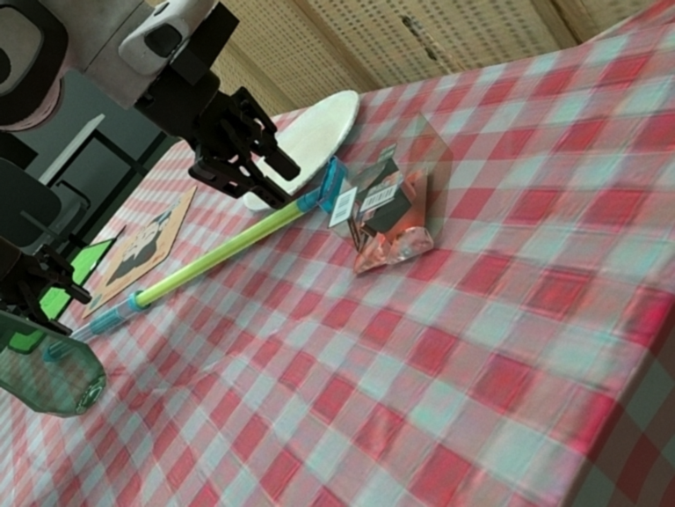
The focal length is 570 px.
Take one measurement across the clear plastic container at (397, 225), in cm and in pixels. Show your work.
Actual span: about 12.8 cm
Opposite edges: (366, 270), (451, 151)
Span in pixels = sqrt((451 - 366)^2 + (270 - 151)^2) = 146 px
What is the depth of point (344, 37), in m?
1.172
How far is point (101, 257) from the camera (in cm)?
122.8
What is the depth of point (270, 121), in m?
0.617
